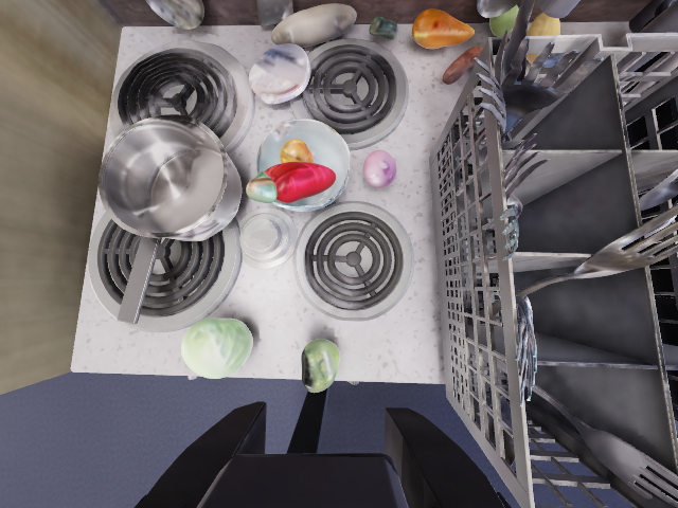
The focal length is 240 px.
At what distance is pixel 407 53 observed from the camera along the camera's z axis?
270mm

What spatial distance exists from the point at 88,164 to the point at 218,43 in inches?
7.83

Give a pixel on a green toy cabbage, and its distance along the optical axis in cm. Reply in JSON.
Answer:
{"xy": [212, 344], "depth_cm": 18.3}

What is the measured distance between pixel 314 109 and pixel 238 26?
15.2 cm

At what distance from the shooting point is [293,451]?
31.5 centimetres

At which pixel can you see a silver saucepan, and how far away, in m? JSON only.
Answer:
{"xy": [192, 202], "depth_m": 0.238}

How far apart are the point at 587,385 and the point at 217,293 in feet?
0.969

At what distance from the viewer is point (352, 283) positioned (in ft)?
0.740

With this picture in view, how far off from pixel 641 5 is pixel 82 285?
66.4 cm

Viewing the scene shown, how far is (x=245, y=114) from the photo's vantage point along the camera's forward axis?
0.840 ft

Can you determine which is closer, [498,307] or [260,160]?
[498,307]

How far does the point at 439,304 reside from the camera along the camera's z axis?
23.5cm

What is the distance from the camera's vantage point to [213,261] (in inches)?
9.13

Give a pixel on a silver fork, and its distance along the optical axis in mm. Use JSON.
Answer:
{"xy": [631, 457], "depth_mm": 118}

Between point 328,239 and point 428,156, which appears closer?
point 328,239

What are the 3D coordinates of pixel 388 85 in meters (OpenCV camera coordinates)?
(0.055, -0.187, 0.261)

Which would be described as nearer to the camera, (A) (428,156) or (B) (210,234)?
(B) (210,234)

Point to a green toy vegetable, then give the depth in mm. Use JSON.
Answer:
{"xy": [323, 368], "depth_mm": 196}

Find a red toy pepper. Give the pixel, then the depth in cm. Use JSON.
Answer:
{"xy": [268, 183], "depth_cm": 19.2}

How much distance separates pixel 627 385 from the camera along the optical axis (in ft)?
0.422

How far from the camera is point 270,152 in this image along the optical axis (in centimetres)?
23.5

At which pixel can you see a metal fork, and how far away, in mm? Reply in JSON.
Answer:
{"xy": [534, 94], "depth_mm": 120}

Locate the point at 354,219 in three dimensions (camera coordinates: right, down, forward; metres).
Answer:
(0.016, -0.035, 0.239)
